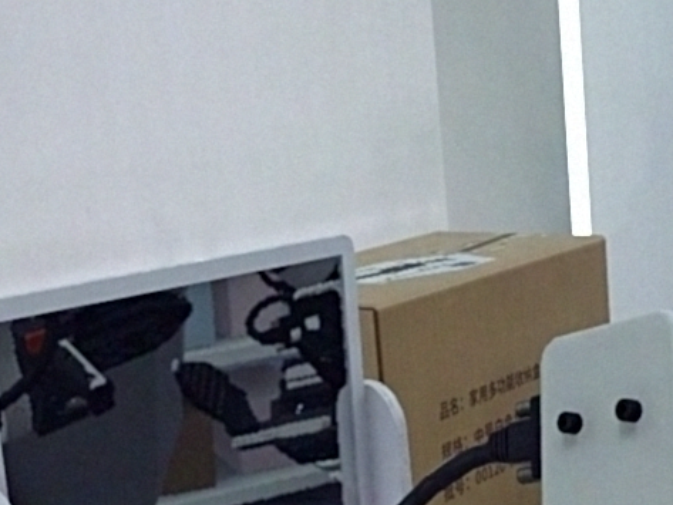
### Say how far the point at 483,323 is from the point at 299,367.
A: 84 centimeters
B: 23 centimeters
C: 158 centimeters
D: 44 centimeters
D

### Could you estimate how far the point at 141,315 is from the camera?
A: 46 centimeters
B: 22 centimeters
A

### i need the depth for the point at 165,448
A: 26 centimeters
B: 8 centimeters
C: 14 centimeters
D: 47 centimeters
D

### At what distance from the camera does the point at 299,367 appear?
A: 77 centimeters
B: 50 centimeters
B

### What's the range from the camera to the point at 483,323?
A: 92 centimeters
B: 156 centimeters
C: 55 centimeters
A

